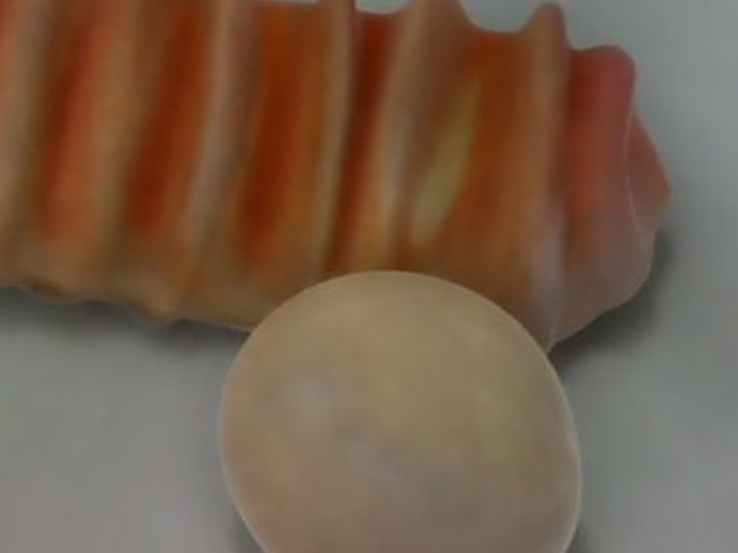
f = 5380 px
How far away does the spot at (4, 439) sit from the point where this was shot? -> about 35.1 inches
Give me the range from the camera to the spot at (329, 307). -> about 33.8 inches
If I'm looking through this camera, how far away is the spot at (28, 258)? -> about 35.2 inches
What's the z-distance of the spot at (666, 203) from the camera? -> about 35.8 inches
How far into the scene is the spot at (516, 26), counting from the camera? -> about 37.3 inches
